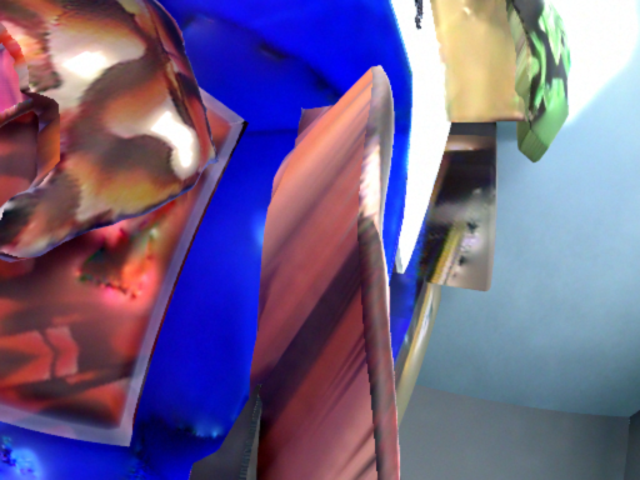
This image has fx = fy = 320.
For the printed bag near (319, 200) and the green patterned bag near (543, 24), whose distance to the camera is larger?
green patterned bag
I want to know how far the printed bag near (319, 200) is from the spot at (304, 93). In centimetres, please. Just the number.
28.6
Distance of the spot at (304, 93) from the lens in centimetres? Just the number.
34.2
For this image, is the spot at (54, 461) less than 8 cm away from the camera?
no
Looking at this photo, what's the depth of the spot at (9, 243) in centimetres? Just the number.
14.5
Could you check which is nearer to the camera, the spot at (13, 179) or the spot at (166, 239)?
spot at (13, 179)
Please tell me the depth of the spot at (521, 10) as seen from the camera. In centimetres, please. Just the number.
49.0
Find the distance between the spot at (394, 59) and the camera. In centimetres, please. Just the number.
26.3
